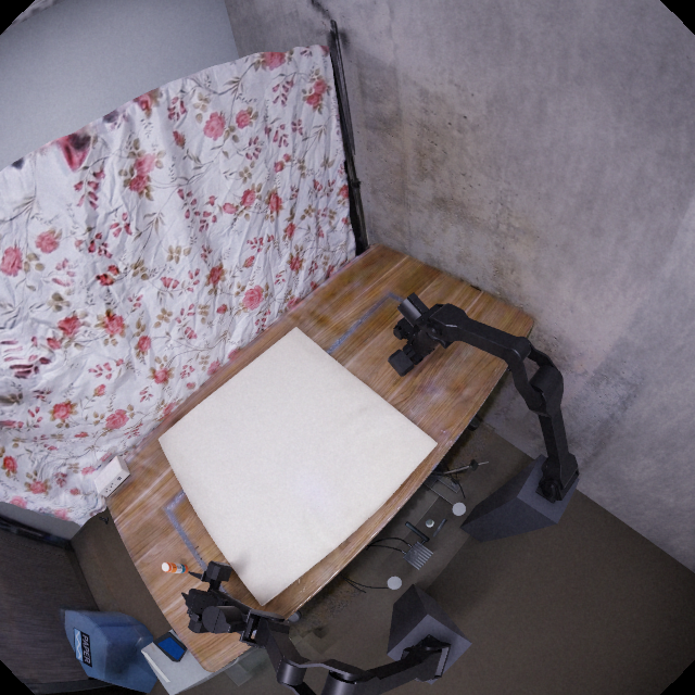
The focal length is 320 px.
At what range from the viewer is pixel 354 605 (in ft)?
3.923

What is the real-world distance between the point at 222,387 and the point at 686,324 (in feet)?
4.708

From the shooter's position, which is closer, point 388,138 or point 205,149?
point 205,149

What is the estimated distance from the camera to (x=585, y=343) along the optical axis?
2.852 ft

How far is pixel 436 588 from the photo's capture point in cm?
119.2

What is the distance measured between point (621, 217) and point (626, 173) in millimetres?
120

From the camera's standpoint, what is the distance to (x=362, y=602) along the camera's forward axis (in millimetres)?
1202

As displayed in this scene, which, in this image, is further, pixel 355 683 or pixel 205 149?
pixel 205 149

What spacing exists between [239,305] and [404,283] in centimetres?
59.8

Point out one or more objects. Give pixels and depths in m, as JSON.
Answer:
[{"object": "white board", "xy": [303, 485], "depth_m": 0.770}, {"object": "white power socket box", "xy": [108, 476], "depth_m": 0.802}]

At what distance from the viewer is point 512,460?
1505 millimetres

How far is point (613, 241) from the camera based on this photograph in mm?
611

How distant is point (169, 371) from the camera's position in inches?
34.48

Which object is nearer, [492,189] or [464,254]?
[492,189]

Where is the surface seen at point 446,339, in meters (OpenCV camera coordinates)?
(0.208, -0.017, 0.652)

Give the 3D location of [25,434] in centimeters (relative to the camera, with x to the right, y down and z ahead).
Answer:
(-86.9, 23.6, 53.4)

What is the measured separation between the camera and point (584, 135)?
1.626ft

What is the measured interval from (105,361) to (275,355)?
1.761ft
